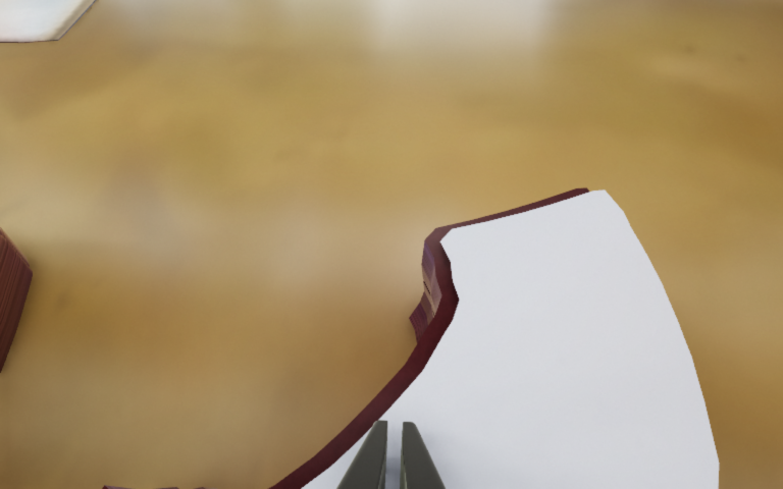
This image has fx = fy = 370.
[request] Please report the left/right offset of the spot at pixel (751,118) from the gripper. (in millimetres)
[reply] Right by 302 millimetres
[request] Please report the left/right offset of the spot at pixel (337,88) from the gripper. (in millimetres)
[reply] Left by 66 millimetres
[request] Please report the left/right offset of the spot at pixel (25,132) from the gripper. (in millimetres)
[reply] Left by 346 millimetres
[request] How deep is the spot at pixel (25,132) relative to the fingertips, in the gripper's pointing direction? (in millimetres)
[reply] 258 millimetres
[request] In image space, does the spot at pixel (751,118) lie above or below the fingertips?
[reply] Above
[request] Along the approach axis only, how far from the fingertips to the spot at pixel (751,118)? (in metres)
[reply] 0.273 metres
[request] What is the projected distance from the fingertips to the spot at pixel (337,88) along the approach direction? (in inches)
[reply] 12.0 inches
